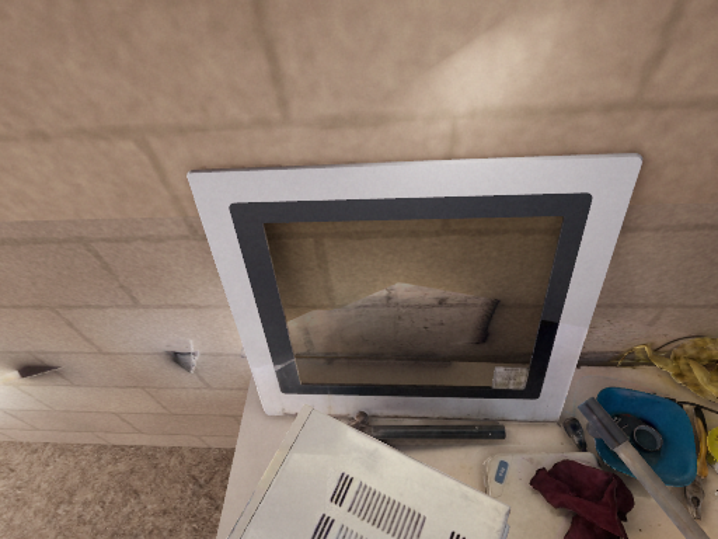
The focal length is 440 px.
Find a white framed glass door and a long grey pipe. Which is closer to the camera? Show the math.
White framed glass door: at (436, 338), depth ≈ 77.2 cm
Long grey pipe: at (627, 454), depth ≈ 56.1 cm
Depths: 56.1 < 77.2
Answer: long grey pipe
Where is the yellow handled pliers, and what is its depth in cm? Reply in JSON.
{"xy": [690, 491], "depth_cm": 77.8}
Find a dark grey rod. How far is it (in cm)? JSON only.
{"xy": [361, 426], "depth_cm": 89.0}
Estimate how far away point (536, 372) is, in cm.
79.8
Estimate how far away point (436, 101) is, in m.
0.518
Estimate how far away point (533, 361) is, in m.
0.782
